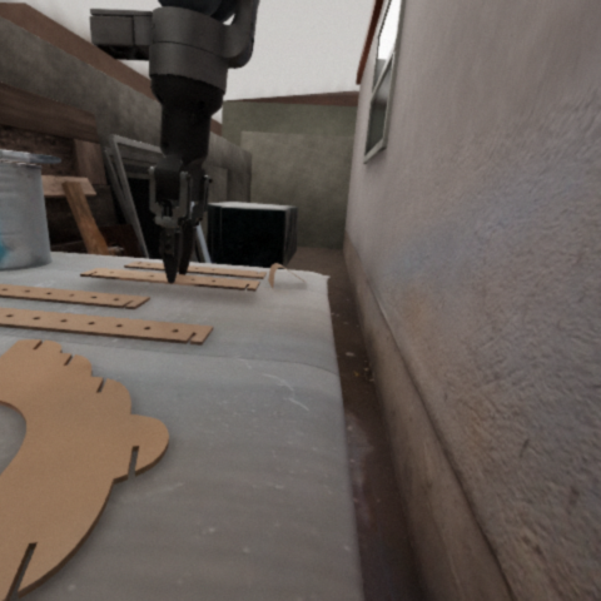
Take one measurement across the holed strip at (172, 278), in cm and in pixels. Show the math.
Actual span ≈ 20.4 cm
Endpoints: (84, 271), (257, 286)
Span in the image = √((257 - 84)² + (286 - 271)²) = 174 px
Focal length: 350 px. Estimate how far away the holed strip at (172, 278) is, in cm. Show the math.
Distance from the camera = focal length × actual span / span in the image = 350 × 20.4 / 174 = 41.0 cm
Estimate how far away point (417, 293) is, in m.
1.044
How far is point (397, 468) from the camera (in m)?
1.090
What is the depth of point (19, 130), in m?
1.183
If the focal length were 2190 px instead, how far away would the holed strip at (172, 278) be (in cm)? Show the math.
Distance from the camera = focal length × actual span / span in the image = 2190 × 20.4 / 174 = 256.8 cm
